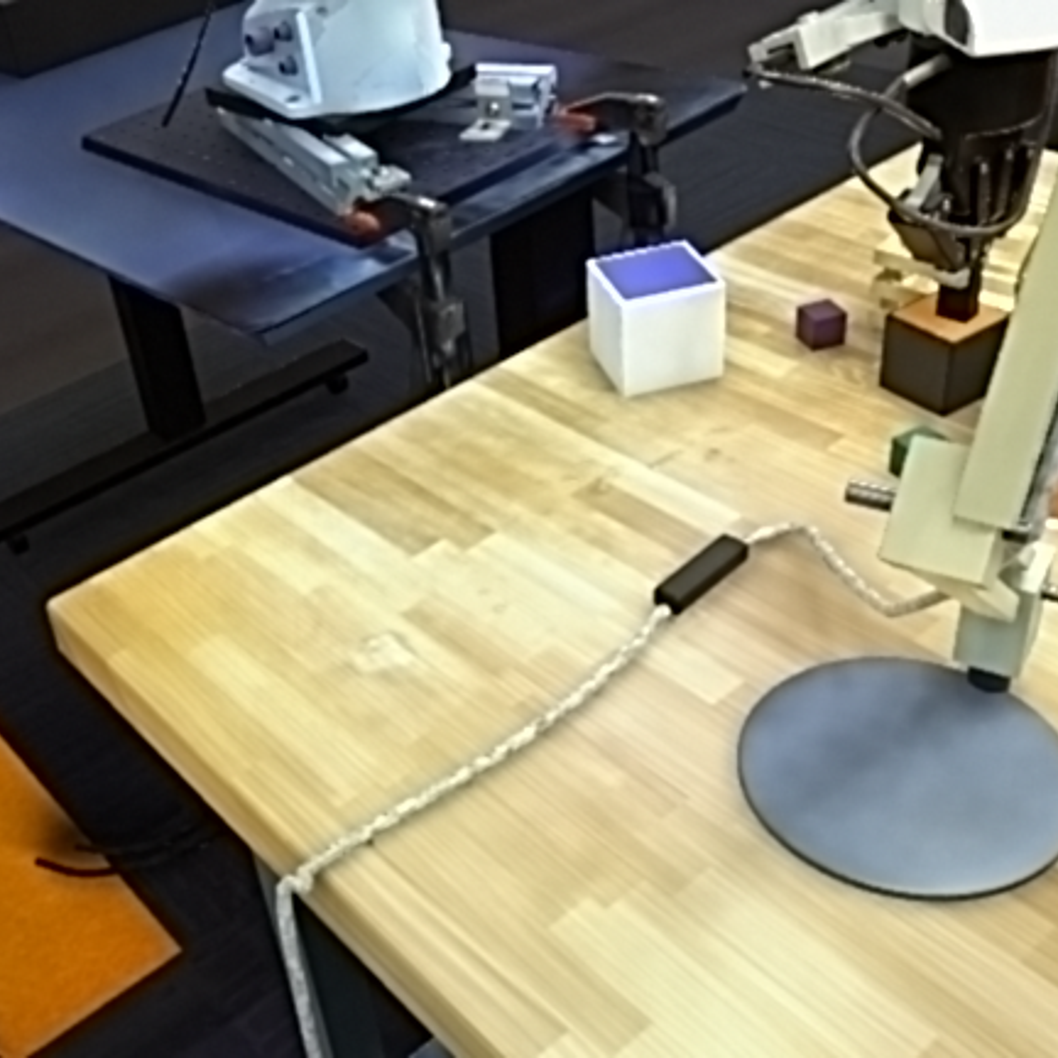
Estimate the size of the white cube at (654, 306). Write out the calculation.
True span ≈ 9.7 cm
Edge pixels: (643, 250), (672, 386)
Span in the image = sqrt((672 - 643)^2 + (386 - 250)^2) = 139 px
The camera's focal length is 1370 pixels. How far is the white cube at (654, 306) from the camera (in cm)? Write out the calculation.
Distance = focal length * true span / span in the image = 1370 * 9.7 / 139 = 95.6 cm
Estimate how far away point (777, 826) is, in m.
0.614
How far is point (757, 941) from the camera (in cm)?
57.6
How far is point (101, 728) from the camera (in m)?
1.798
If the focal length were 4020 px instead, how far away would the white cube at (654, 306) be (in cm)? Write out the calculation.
Distance = focal length * true span / span in the image = 4020 * 9.7 / 139 = 280.5 cm
